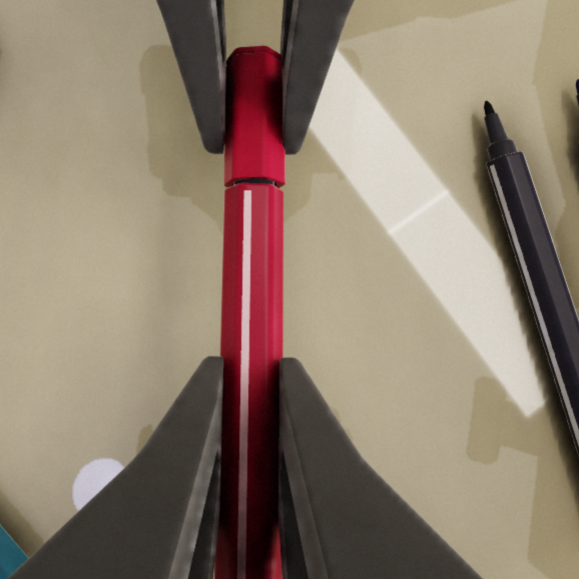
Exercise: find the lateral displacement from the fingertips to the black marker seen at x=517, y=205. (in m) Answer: Right 0.070 metres
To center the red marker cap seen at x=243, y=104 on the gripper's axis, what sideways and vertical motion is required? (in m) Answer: Left 0.001 metres and up 0.042 metres
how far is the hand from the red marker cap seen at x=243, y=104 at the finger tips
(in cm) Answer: 5.0 centimetres
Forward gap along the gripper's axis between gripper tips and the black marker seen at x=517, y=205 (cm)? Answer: 6.3 centimetres
